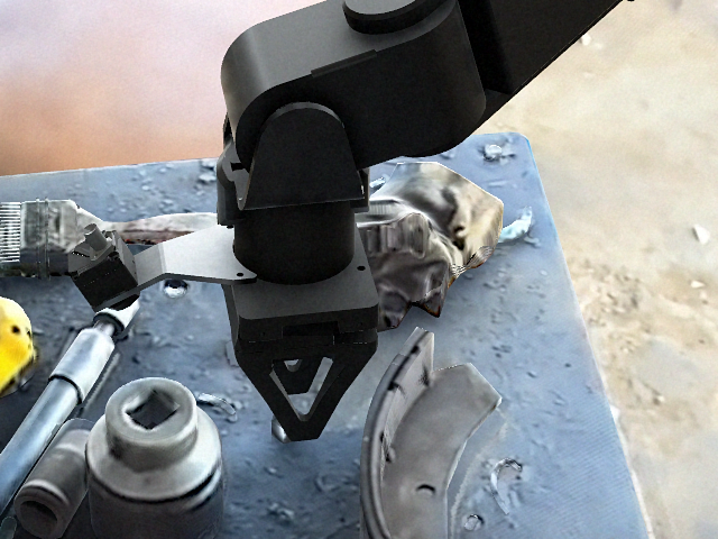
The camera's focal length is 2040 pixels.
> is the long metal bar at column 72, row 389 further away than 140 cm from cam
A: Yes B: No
B: No
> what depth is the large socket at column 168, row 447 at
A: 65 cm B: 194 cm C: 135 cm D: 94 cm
D: 94 cm
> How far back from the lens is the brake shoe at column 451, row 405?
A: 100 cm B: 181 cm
A: 100 cm
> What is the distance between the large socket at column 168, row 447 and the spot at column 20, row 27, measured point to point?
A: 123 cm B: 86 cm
B: 86 cm
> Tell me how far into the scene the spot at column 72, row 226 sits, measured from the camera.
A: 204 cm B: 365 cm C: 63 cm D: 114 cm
D: 114 cm
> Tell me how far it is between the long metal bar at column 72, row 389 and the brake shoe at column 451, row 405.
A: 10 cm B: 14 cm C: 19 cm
C: 19 cm
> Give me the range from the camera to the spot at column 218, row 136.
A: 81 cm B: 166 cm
B: 166 cm
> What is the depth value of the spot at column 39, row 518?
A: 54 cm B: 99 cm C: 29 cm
B: 99 cm
